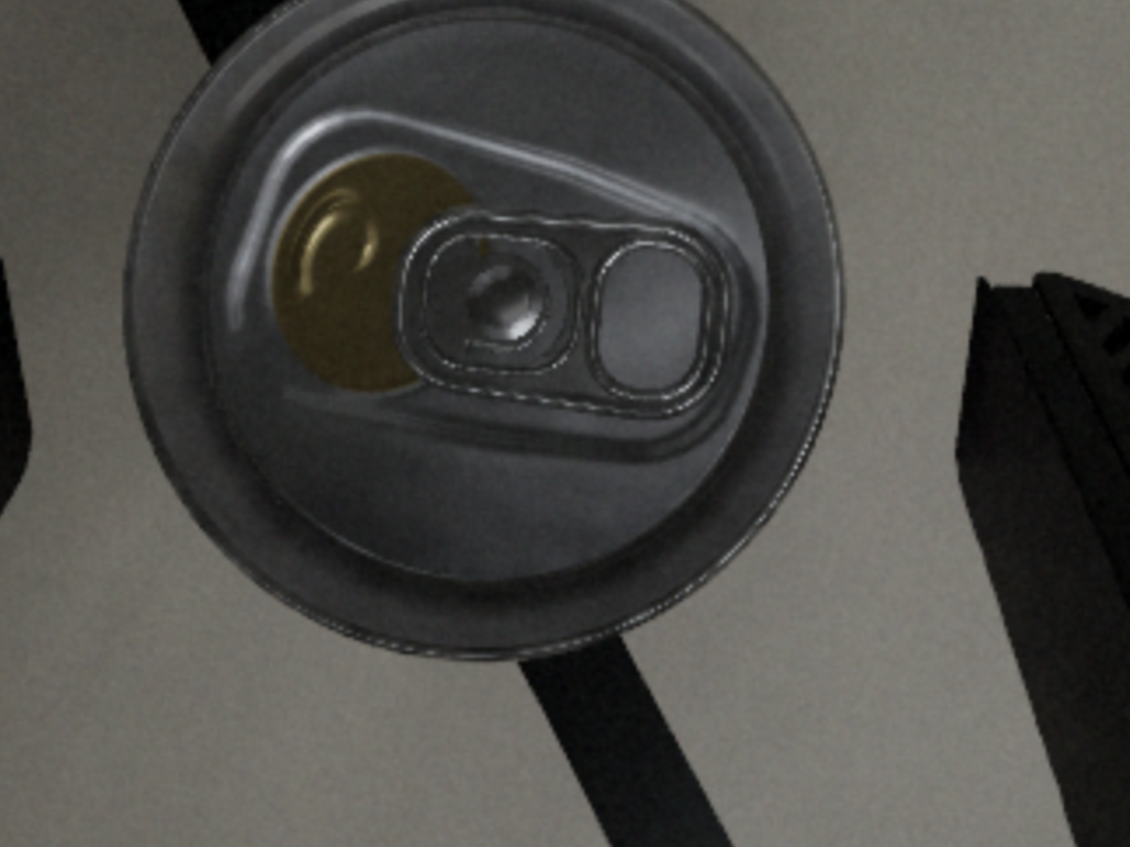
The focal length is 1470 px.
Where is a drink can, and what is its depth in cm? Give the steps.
Location: (505, 442)
Edges: (122, 301), (846, 301)
Apparent size = 846 - 122 = 724 px
True size ~ 5.5 cm
Distance from the camera = focal length * true size / apparent size = 1470 * 5.5 / 724 = 11.2 cm
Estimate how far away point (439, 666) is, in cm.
25.7
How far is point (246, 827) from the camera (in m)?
0.253
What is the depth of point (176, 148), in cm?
11.1
